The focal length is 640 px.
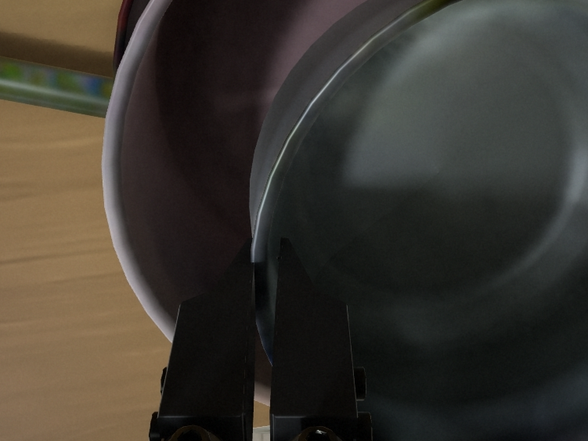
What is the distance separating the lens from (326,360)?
100mm

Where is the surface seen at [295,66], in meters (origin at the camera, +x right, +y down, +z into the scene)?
(0.000, -0.037, 0.155)

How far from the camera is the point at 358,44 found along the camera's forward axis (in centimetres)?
12.3

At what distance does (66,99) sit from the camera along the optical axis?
20.0cm

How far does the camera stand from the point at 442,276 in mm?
206

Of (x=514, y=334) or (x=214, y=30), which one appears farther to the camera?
(x=214, y=30)

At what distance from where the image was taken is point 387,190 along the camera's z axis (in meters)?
0.19

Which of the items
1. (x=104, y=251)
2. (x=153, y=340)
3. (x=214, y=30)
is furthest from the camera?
(x=153, y=340)

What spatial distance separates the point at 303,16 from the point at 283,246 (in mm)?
117

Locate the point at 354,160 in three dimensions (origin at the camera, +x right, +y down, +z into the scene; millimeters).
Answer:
(18, -18, 186)

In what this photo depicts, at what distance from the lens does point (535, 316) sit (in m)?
0.20

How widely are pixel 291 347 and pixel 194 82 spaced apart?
154 millimetres

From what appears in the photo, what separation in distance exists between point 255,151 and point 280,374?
76 millimetres

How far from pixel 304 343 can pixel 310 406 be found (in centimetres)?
1.3

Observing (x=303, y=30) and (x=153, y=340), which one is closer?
(x=303, y=30)

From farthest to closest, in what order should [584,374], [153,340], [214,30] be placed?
[153,340] > [214,30] > [584,374]

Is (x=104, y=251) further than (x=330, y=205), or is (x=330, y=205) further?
(x=104, y=251)

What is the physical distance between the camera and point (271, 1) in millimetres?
222

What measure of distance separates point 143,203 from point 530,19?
0.12 metres

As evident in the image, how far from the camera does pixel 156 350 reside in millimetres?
331

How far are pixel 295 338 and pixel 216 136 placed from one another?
0.16m

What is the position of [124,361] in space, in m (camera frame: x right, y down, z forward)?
(-0.089, 0.074, 0.333)

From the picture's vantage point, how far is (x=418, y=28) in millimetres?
172
